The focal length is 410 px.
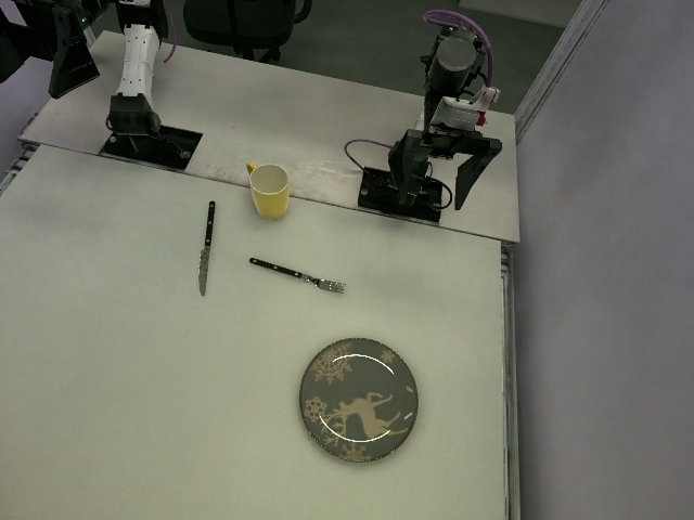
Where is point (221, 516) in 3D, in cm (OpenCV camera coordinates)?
(-19.8, 40.6, 64.4)

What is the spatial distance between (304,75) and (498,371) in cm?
92.5

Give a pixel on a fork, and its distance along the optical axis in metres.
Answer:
(322,284), 0.853 metres

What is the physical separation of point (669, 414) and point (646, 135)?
15.57 inches

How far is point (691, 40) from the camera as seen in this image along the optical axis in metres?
0.557

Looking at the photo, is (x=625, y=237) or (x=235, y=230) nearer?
(x=625, y=237)

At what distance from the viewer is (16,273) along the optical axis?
79.9 centimetres

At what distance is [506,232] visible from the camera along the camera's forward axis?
96.5 centimetres

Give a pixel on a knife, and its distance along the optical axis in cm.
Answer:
(206, 258), 85.3 cm

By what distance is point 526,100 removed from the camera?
3.609ft

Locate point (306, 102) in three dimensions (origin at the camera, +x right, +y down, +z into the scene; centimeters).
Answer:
(-11.0, -42.8, 110.5)

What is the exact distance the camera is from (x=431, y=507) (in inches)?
26.75

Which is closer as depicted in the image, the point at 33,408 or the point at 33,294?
the point at 33,408

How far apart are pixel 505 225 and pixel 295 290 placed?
0.524 metres

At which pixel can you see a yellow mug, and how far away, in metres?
[271, 189], 0.932 metres

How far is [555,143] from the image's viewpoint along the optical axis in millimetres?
894

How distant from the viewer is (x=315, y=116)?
1.083 meters

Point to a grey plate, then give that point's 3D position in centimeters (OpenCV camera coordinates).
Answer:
(349, 394), at (0.5, 24.8, 74.8)

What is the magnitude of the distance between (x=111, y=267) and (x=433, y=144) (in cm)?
67.1

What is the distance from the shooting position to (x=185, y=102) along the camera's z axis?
1060 millimetres

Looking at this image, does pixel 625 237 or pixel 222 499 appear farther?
pixel 222 499
